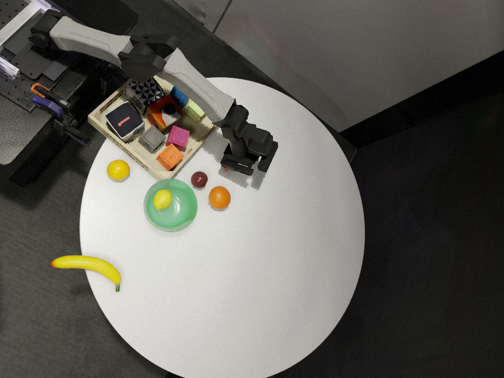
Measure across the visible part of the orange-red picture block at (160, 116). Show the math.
Real span ~ 10.5 cm
Edge pixels: (149, 123), (178, 106)
Span in the image = sqrt((178 - 149)**2 + (123 - 106)**2) = 34 px
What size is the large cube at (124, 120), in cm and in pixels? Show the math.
Real span ~ 10.1 cm
Edge pixels: (115, 107), (136, 136)
Span in the image = sqrt((136 - 115)**2 + (136 - 107)**2) = 36 px
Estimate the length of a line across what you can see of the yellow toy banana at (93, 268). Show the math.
Real span ~ 16.1 cm
Edge pixels: (61, 256), (121, 279)
Span in the image = sqrt((121 - 61)**2 + (279 - 256)**2) = 64 px
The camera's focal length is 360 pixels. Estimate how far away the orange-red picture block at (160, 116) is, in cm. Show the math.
Distance from the camera = focal length * real span / span in the image = 360 * 10.5 / 34 = 111.2 cm
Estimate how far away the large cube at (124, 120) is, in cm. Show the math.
Distance from the camera = focal length * real span / span in the image = 360 * 10.1 / 36 = 101.0 cm
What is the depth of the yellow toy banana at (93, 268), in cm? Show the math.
Distance from the camera = focal length * real span / span in the image = 360 * 16.1 / 64 = 90.6 cm
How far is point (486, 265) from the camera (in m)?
1.088
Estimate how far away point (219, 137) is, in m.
1.197
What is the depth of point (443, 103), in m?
1.776
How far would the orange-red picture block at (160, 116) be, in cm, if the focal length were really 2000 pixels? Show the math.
Distance from the camera = focal length * real span / span in the image = 2000 * 10.5 / 34 = 617.6 cm
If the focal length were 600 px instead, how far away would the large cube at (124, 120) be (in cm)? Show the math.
Distance from the camera = focal length * real span / span in the image = 600 * 10.1 / 36 = 168.3 cm
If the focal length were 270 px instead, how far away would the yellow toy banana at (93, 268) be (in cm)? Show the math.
Distance from the camera = focal length * real span / span in the image = 270 * 16.1 / 64 = 67.9 cm
